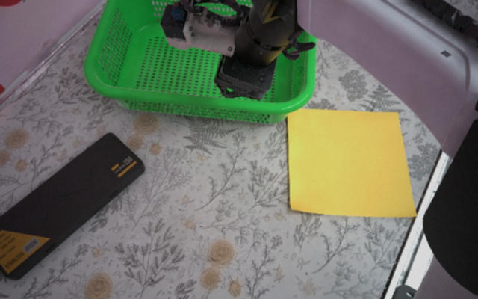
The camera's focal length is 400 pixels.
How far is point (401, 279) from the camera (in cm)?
59.9
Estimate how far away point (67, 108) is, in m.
0.722
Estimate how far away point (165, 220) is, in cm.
62.7
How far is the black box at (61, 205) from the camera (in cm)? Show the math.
True size ≈ 9.4 cm
Endpoints: (43, 183), (80, 227)
Apparent size = √((80 - 43)² + (227 - 183)²) = 57 px
Depth = focal length · true size / apparent size = 400 · 9.4 / 57 = 66.0 cm
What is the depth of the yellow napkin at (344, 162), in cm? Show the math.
True size ≈ 20.0 cm
Endpoints: (289, 161), (406, 164)
Apparent size = √((406 - 289)² + (164 - 161)²) = 117 px
Depth = focal length · true size / apparent size = 400 · 20.0 / 117 = 68.4 cm
